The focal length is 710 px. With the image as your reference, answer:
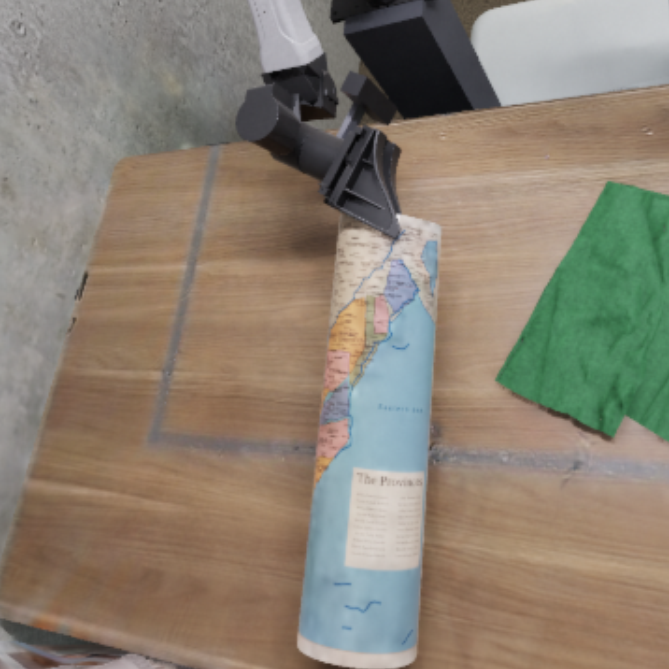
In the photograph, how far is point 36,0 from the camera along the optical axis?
1097mm

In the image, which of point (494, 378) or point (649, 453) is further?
point (494, 378)

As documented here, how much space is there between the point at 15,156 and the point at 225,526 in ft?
2.10

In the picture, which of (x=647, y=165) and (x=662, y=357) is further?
(x=647, y=165)

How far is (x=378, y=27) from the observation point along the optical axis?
1.08 m

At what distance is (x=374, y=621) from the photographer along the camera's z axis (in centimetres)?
73.3

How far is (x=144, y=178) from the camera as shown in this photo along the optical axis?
1.22 m

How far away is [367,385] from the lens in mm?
752

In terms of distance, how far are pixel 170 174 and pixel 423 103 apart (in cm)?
48.5

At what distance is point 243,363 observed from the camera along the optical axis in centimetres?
101.7

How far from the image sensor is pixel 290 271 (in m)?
1.02

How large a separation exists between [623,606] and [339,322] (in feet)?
1.29

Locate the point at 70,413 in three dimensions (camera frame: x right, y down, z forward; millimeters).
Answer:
(-404, 113, 1141)

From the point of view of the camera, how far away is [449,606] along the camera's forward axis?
809 millimetres

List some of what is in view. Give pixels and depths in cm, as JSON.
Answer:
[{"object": "patterned tube", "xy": [365, 569], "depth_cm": 73.6}]

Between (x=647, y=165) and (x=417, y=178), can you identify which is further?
(x=417, y=178)

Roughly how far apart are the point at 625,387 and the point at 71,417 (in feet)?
2.65

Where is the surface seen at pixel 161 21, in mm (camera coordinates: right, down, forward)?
(-349, -635, 1358)
